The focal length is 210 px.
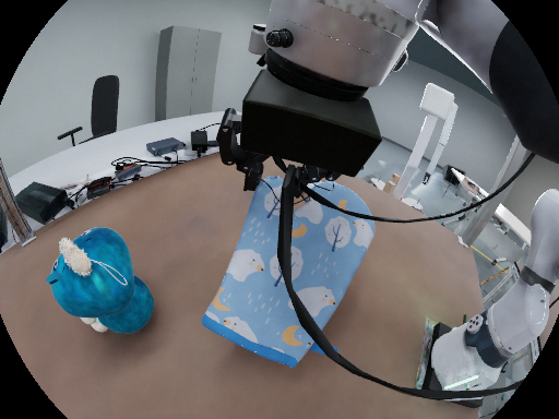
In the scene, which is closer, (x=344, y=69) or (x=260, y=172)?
(x=344, y=69)

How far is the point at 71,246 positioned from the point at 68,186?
68.3 centimetres

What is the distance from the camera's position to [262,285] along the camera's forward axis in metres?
0.216

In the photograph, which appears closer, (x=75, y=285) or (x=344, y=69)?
(x=344, y=69)

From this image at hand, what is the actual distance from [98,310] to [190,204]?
407mm

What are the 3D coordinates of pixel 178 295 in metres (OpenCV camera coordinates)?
(-0.186, 0.157, 0.324)

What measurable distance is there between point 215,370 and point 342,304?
0.881ft

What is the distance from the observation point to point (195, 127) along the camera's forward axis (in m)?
1.149

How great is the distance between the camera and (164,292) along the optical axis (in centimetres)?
31.8

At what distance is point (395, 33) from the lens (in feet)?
0.202

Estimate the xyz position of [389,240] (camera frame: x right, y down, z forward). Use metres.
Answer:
(0.341, 0.097, 0.571)

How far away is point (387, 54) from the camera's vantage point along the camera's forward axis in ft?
0.245

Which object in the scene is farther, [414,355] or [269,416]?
[414,355]

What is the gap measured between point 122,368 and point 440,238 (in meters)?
1.008

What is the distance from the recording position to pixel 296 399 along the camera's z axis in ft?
0.705

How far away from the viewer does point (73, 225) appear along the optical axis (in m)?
0.359

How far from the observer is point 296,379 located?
244 mm

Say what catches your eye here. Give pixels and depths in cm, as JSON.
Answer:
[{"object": "flat rectangular box", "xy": [174, 142], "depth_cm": 82.2}, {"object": "small blue doll", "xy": [120, 298], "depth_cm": 17.2}, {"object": "big adapter", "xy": [200, 140], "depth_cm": 83.6}]
